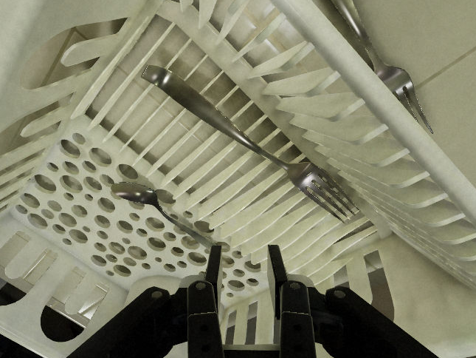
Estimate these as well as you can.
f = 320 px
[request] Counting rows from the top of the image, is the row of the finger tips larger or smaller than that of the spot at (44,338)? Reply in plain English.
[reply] The row number is smaller for the finger tips.
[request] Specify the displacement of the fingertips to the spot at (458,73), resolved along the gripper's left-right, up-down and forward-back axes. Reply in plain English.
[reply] 151mm to the right, 110mm up and 57mm forward from the fingertips.
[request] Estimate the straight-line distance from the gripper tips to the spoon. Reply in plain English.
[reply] Close to 174mm.
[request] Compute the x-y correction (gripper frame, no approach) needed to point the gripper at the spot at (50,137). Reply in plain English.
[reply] To line the gripper up with the spot at (50,137) in its own frame, it should move 175mm to the left and 56mm up.
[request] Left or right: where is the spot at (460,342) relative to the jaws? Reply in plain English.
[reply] right
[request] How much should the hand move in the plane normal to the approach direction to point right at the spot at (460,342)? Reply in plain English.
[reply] To center the spot at (460,342) on the tool axis, the gripper moves 142mm to the right and 62mm down.
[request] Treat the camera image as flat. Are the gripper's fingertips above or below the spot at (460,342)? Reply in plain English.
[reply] In the camera image, the gripper's fingertips are above the spot at (460,342).
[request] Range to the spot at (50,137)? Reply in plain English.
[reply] Somewhere near 290mm.
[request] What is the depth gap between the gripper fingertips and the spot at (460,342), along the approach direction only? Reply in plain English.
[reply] The spot at (460,342): 5mm.
